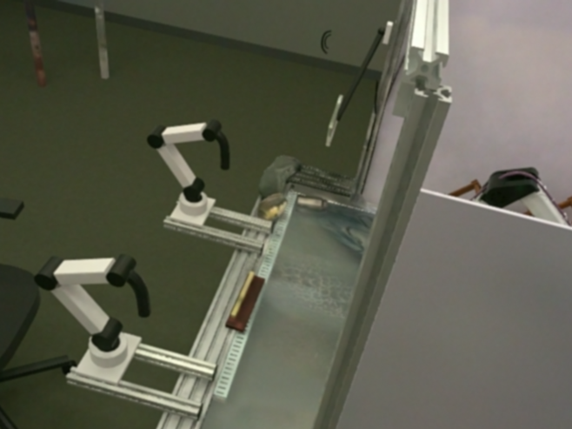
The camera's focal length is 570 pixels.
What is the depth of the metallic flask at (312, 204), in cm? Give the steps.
Physical size ~ 10.6 cm
Endpoints: (295, 202), (326, 206)
Size in the image = sqrt((326 - 295)**2 + (206 - 202)**2) = 31 px
Depth = focal length * physical size / size in the image = 570 * 10.6 / 31 = 194.9 cm
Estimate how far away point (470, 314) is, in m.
0.58
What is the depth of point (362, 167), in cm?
189.4
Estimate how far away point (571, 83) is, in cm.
161.7
